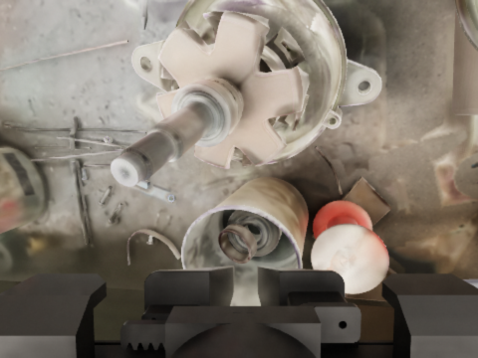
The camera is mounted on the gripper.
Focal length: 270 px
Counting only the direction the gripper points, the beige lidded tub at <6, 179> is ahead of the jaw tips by 0.13 meters.
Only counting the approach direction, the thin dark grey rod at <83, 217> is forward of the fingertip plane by 0.16 meters.
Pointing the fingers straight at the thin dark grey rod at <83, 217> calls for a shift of 0.21 meters to the left and 0.01 meters up.
